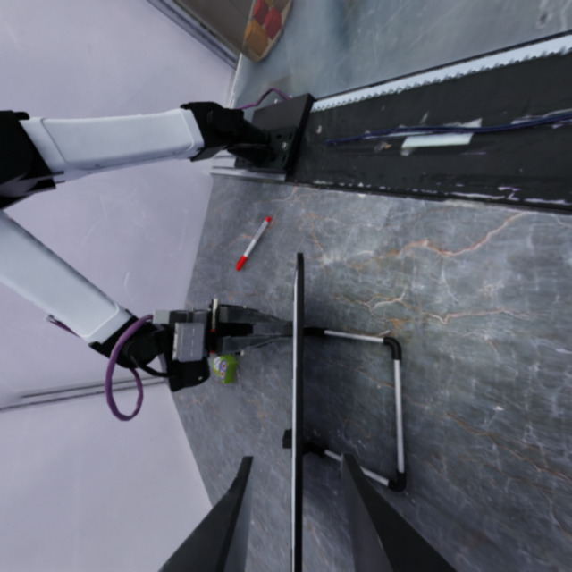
Question: From where this photo was taken, how far away is the whiteboard stand at pixel x=393, y=486?
Answer: About 24.4 cm.

Question: Which of these is closer to the viewer: the spot at x=232, y=163 or the spot at x=43, y=288?
Answer: The spot at x=43, y=288.

Question: Depth check: is the spot at x=391, y=248 in front of the green owl toy block at pixel x=227, y=371 from the camera's point of view? Answer yes or no.
Answer: Yes.

Question: what depth is the spot at x=511, y=458 at
Answer: About 19.3 cm.

Question: hey which is further back, the spot at x=427, y=32 or the spot at x=535, y=22
Answer: The spot at x=427, y=32.

